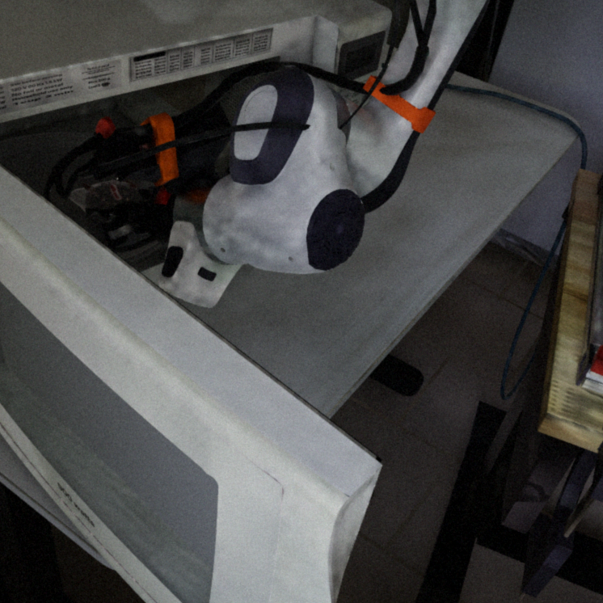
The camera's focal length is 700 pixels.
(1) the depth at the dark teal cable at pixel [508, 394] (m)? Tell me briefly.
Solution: The dark teal cable at pixel [508, 394] sits about 1.69 m away.
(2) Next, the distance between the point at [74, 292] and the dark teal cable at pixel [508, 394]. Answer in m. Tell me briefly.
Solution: Somewhere around 1.46 m.
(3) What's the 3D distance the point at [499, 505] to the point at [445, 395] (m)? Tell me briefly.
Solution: About 0.54 m, straight-line.
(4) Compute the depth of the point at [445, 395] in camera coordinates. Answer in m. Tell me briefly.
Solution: It's 1.80 m away.
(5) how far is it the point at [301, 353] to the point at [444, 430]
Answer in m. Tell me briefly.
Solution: The distance is about 1.01 m.
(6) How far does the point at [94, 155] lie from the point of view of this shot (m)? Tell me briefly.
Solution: It's about 0.62 m away.
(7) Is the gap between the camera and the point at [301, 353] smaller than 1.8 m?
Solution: Yes.
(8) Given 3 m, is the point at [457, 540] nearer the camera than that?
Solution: Yes.
